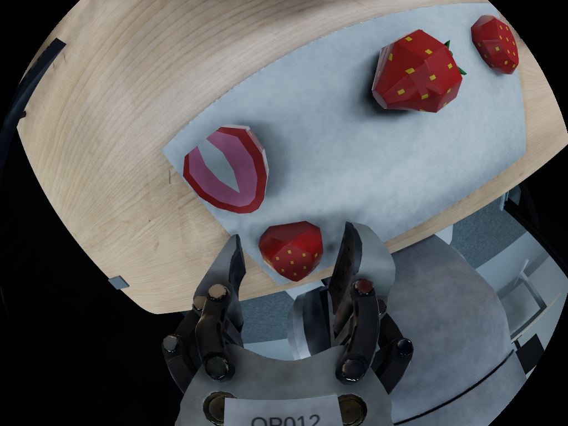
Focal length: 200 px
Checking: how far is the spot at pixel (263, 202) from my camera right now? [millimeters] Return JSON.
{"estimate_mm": 122}
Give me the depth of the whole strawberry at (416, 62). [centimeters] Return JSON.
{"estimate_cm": 4.9}
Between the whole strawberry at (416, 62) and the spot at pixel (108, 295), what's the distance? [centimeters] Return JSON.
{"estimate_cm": 142.1}
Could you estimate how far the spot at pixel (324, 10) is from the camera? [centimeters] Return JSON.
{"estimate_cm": 6.8}
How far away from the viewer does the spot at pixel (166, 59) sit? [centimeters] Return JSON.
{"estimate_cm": 8.1}
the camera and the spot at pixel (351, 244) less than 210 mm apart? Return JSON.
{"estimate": true}
